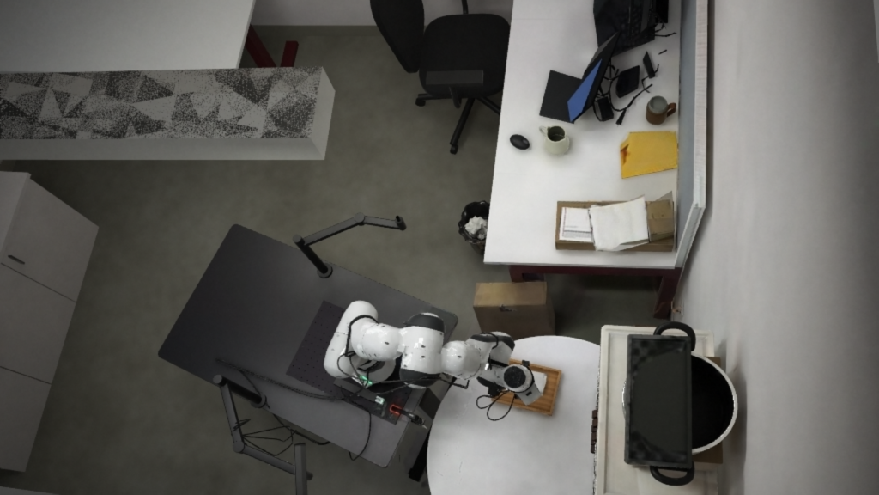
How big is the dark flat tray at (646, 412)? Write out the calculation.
Real size ≈ 29.9 cm
Opposite edges: (657, 335), (657, 465)
Size in pixels = 465 - 335 = 130 px
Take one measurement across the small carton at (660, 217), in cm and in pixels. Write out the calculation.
Real size ≈ 15.5 cm
Opposite edges: (658, 198), (663, 238)
Size in pixels = √((663 - 658)² + (238 - 198)²) = 40 px
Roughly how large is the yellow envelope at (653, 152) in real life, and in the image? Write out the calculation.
Real size ≈ 22.8 cm
Opposite edges: (620, 155), (677, 151)
Size in pixels = √((677 - 620)² + (155 - 151)²) = 57 px
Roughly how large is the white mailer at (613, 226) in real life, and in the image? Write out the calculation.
Real size ≈ 20.7 cm
Opposite edges: (593, 231), (646, 219)
Size in pixels = √((646 - 593)² + (231 - 219)²) = 54 px
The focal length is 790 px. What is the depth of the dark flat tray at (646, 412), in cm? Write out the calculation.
Distance = focal length · real size / size in pixels = 790 · 29.9 / 130 = 181.7 cm
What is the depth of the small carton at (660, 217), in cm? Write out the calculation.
Distance = focal length · real size / size in pixels = 790 · 15.5 / 40 = 306.1 cm
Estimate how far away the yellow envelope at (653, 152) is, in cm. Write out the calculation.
Distance = focal length · real size / size in pixels = 790 · 22.8 / 57 = 316.0 cm
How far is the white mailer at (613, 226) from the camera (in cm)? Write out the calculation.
Distance = focal length · real size / size in pixels = 790 · 20.7 / 54 = 302.8 cm
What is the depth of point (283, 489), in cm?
372.9
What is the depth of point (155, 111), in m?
1.306
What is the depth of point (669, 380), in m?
1.831
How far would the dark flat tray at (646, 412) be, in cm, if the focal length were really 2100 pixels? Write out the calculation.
Distance = focal length · real size / size in pixels = 2100 · 29.9 / 130 = 483.0 cm
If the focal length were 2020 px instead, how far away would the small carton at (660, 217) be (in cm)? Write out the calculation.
Distance = focal length · real size / size in pixels = 2020 · 15.5 / 40 = 782.8 cm
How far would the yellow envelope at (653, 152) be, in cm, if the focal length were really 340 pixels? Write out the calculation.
Distance = focal length · real size / size in pixels = 340 · 22.8 / 57 = 136.0 cm
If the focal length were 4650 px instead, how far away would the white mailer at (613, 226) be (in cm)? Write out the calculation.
Distance = focal length · real size / size in pixels = 4650 · 20.7 / 54 = 1782.5 cm
